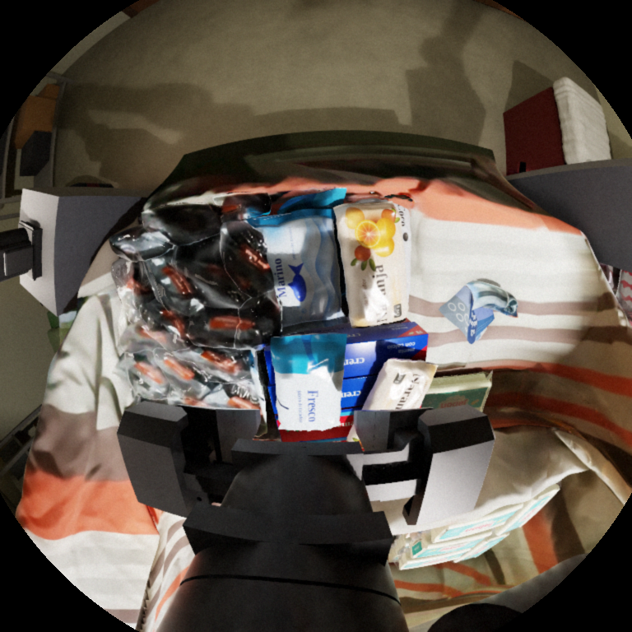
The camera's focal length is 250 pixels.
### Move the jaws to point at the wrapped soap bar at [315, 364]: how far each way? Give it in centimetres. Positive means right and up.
(0.7, 4.0)

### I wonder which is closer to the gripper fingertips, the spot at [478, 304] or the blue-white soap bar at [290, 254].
blue-white soap bar at [290, 254]

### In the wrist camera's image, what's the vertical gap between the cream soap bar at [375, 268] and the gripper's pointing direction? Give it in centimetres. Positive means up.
11.7

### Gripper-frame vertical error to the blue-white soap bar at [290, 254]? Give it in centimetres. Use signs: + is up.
13.0

